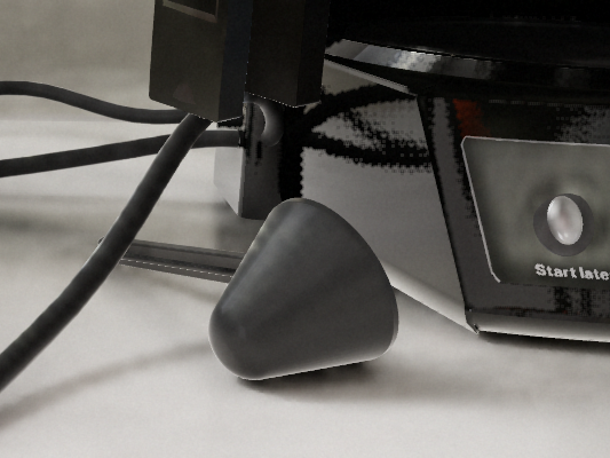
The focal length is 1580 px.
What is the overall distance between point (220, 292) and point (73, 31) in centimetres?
27.2

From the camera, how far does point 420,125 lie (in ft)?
1.16

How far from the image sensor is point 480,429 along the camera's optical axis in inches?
11.24

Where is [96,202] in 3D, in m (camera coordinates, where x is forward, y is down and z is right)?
(0.462, -0.008, -0.061)

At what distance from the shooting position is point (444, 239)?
1.136 ft

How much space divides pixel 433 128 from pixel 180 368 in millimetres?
83

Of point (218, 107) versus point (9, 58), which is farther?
point (9, 58)

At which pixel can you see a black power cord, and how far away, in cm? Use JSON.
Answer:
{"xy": [115, 243], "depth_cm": 32.3}

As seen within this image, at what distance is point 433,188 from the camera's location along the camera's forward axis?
35.0 centimetres

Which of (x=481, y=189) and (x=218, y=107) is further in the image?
(x=481, y=189)

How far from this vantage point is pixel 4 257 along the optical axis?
0.39 meters

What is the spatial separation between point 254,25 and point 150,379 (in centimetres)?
7.6

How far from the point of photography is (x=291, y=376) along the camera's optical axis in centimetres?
31.1

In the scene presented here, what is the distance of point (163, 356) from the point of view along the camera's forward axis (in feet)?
1.04

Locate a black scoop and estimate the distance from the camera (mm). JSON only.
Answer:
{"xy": [288, 284], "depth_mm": 298}

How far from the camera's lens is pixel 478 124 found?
1.153 feet

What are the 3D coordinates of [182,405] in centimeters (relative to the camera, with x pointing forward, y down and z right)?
(29.0, 3.2, -2.2)

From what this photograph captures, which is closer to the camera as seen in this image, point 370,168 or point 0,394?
point 0,394

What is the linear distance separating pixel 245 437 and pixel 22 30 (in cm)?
36.8
